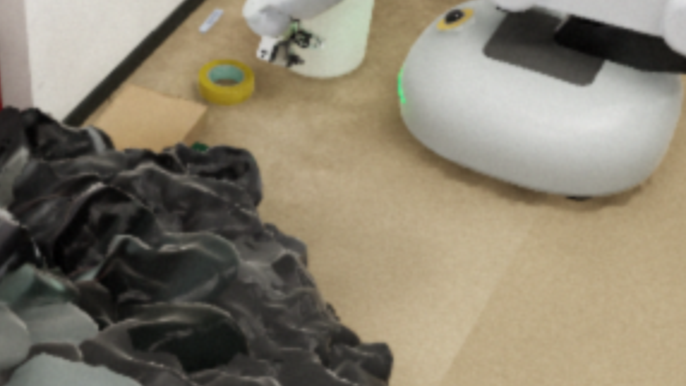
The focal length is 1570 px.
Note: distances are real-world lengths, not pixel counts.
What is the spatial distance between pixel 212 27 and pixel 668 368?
1.427m

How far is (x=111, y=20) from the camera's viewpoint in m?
3.490

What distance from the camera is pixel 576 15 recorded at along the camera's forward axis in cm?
330.5

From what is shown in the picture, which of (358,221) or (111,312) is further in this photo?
(358,221)

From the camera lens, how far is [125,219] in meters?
2.977

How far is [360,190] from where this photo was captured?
133.56 inches

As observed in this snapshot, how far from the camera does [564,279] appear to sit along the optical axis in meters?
3.223

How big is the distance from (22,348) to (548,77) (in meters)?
1.351

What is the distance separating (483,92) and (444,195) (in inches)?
9.49

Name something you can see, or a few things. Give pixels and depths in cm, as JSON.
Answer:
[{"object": "yellow tape roll", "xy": [231, 99], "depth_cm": 357.3}, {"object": "black bag", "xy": [236, 161], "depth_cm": 328.7}]

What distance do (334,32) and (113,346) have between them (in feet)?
3.973

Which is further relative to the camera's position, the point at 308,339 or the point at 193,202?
the point at 193,202

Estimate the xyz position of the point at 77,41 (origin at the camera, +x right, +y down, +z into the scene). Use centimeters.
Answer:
(-56.8, -32.4, 337.7)

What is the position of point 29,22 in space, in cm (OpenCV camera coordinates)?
(-62.8, -34.2, 316.2)

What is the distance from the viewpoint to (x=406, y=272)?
10.522 feet

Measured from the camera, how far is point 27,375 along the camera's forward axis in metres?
2.411

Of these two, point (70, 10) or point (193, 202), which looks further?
point (70, 10)

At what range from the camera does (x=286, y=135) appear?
3.519m
